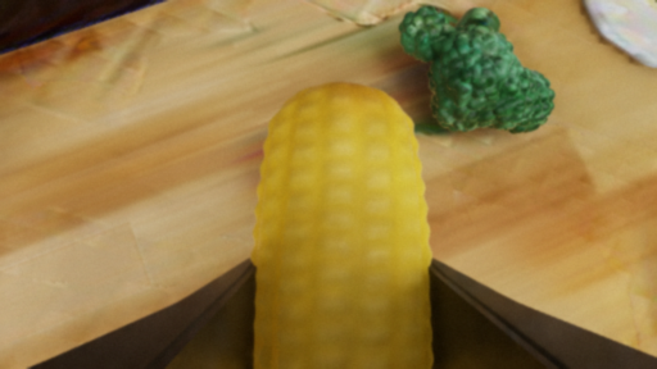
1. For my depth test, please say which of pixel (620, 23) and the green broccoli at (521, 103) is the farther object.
Looks like pixel (620, 23).
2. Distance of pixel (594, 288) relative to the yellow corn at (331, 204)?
I get 14.8cm.
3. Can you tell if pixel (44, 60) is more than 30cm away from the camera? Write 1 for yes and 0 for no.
0
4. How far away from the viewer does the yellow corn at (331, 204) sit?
Its depth is about 8.5cm.
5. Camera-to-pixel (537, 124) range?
The camera is 17.8cm from pixel (537, 124).
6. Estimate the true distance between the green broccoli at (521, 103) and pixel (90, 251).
About 16.0cm.
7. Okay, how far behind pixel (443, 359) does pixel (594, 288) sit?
Looks like 10.3cm.
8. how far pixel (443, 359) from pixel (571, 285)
About 12.7cm apart.
